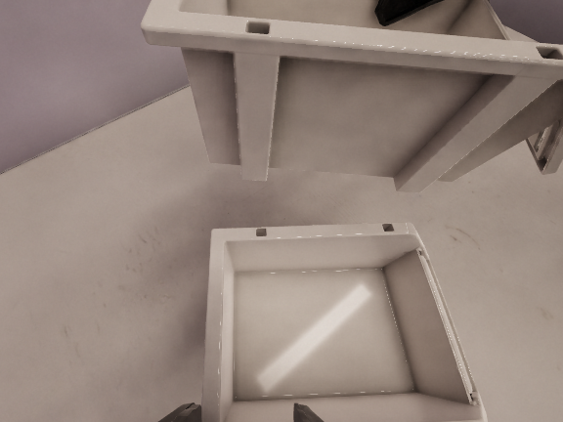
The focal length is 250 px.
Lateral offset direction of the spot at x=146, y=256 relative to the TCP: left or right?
Left

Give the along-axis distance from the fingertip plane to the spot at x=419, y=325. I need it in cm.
8.0 centimetres

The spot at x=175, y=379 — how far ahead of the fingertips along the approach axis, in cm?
12.4 centimetres

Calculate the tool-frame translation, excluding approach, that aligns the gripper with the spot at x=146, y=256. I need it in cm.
14.0 centimetres left; 4.2 centimetres down

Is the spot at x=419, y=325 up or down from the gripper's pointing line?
Down

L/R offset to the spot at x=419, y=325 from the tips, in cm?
13.0 centimetres right

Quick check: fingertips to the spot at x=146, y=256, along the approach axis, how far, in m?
0.215 metres

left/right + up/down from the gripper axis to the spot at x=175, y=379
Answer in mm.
82 millimetres left; 140 millimetres down

